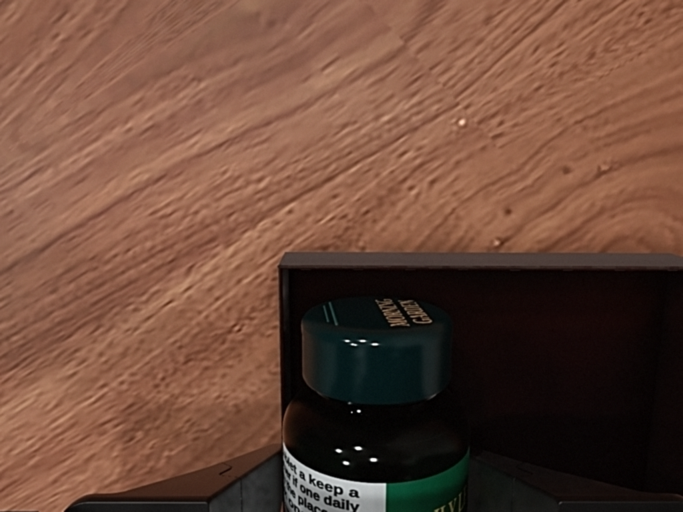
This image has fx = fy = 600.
Estimate the distance from the camera to point (155,209). 19.8 cm
Quick one: the pill bottle at pixel (361,359) nearer the lens than point (144,309)? True or false? True
What's the camera's distance to point (49,510)? 21.7 cm
Of point (508,460) and point (15,185), which has the smaller depth? Point (508,460)
Say the depth of point (511,153). 19.5 cm
Camera distance of point (497,227)? 19.9 cm
Between the pill bottle at pixel (361,359) and point (49,510), how far is it? 15.4 cm
